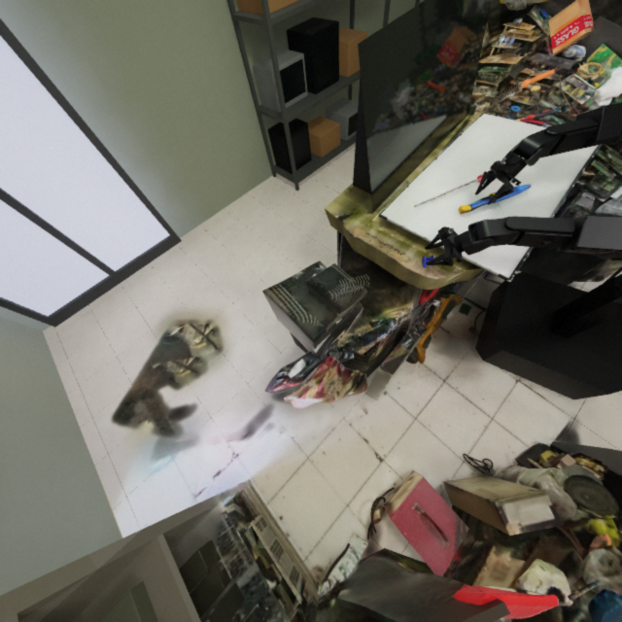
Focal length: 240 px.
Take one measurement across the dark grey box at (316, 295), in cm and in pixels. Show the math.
True size ≈ 40.7 cm
Edge pixels: (301, 270), (343, 340)
Apparent size = √((343 - 301)² + (340 - 270)²) = 82 px
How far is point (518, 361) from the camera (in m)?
1.35
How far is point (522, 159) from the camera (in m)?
0.79
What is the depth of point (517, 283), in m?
1.53
